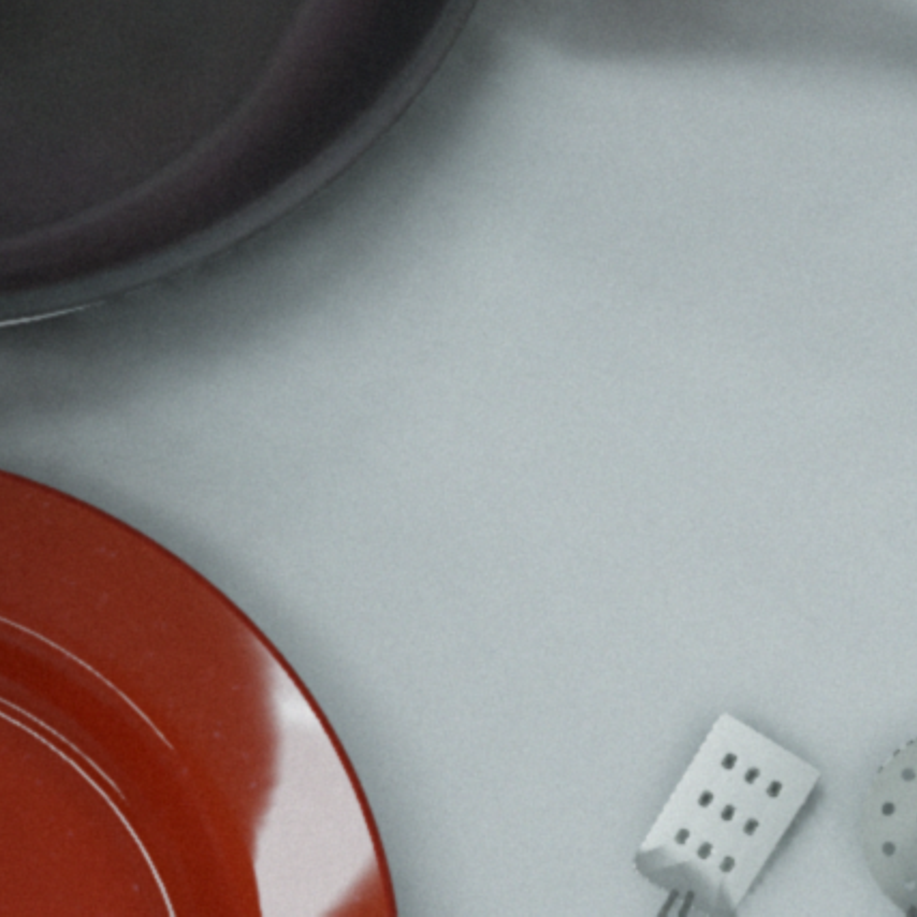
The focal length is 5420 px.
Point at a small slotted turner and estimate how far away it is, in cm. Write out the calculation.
Pixel: (731, 840)
Edges: (668, 799), (766, 859)
Size in the image = sqrt((766 - 668)^2 + (859 - 799)^2) = 115 px
Real size: about 2.7 cm
Depth = focal length * real size / size in the image = 5420 * 2.7 / 115 = 127.3 cm
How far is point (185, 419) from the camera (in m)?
1.33
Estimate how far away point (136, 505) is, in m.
1.32
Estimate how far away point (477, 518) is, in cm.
132.7
